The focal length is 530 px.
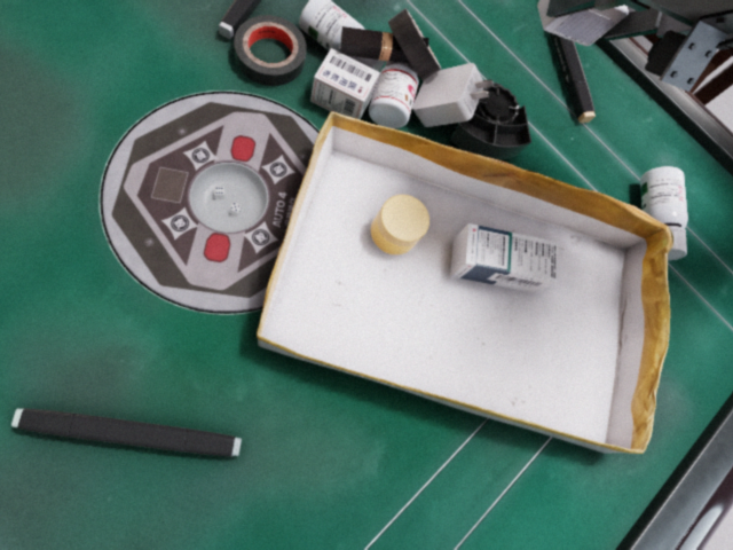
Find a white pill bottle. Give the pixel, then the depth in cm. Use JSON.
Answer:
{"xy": [655, 183], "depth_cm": 48.9}

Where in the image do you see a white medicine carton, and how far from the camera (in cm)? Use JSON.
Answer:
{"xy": [518, 270], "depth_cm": 42.3}

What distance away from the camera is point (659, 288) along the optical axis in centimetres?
43.8

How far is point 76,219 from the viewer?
40.4cm

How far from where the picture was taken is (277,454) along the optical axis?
0.383 metres

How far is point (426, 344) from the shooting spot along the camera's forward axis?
1.400 ft

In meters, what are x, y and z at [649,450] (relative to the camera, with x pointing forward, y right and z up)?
(0.441, 0.229, -0.142)

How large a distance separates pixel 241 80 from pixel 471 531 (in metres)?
0.412

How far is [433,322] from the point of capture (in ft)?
1.422

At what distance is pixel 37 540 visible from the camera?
0.339m

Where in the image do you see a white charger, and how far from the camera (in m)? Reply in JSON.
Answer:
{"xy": [432, 107], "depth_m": 0.461}

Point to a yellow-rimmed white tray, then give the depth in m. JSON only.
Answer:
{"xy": [331, 274], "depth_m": 0.428}

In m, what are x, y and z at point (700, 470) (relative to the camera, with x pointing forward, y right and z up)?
(0.431, 0.264, -0.154)

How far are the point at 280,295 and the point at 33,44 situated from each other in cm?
30.0

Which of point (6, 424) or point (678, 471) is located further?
point (678, 471)

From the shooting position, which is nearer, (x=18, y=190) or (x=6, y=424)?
(x=6, y=424)

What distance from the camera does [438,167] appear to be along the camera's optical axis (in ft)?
1.489

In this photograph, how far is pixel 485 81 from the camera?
0.452 metres

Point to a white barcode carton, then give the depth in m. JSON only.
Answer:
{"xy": [344, 78], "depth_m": 0.449}

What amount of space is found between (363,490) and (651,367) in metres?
0.242

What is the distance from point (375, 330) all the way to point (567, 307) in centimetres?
17.0

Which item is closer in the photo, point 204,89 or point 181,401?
point 181,401
